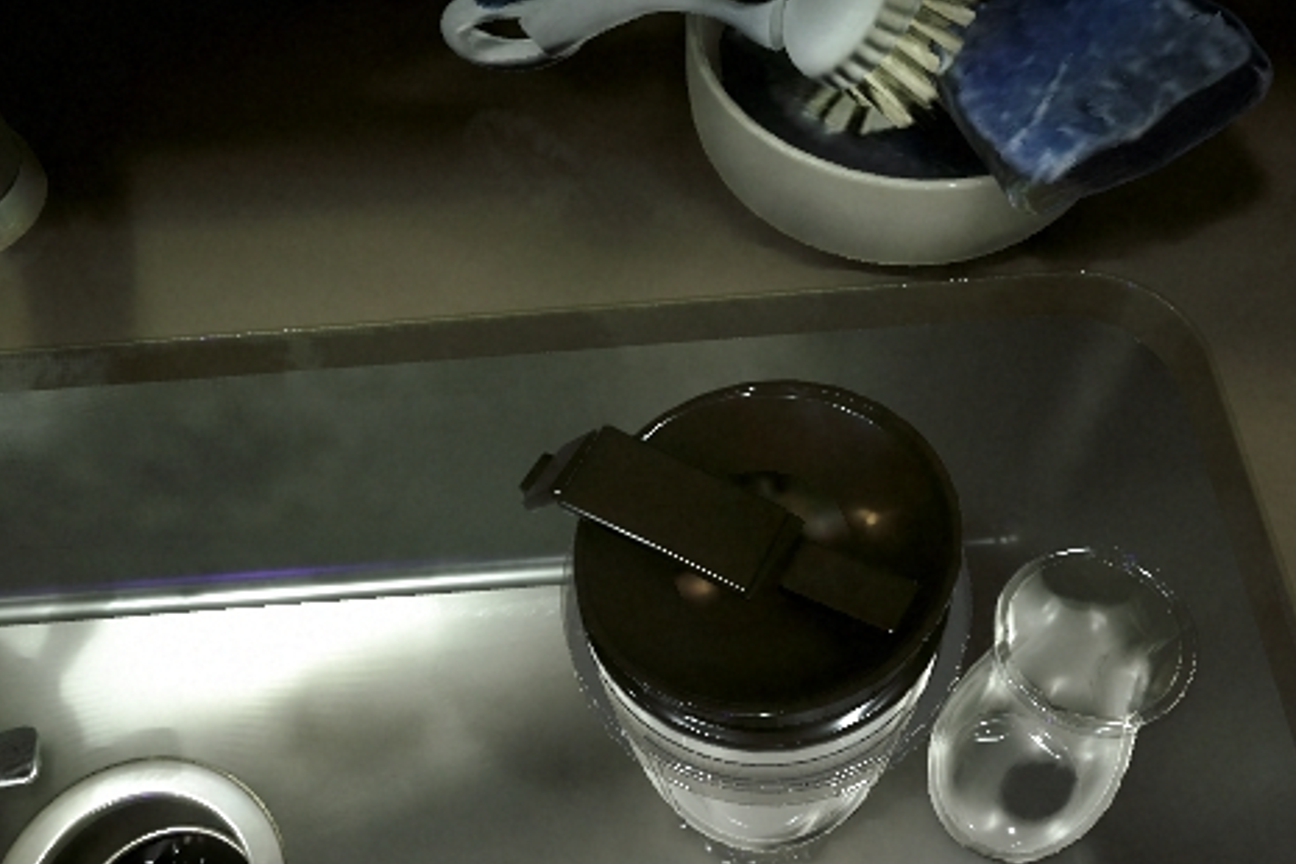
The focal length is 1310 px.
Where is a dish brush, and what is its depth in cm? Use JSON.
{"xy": [567, 9], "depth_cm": 36.7}
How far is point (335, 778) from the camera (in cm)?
51.1
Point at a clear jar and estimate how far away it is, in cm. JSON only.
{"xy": [709, 790], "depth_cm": 33.3}
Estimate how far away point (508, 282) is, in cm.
38.2
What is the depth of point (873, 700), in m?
0.308
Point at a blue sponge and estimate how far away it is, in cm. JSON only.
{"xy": [1029, 87], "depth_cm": 32.9}
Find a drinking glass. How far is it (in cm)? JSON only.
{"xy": [1007, 790], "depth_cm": 39.9}
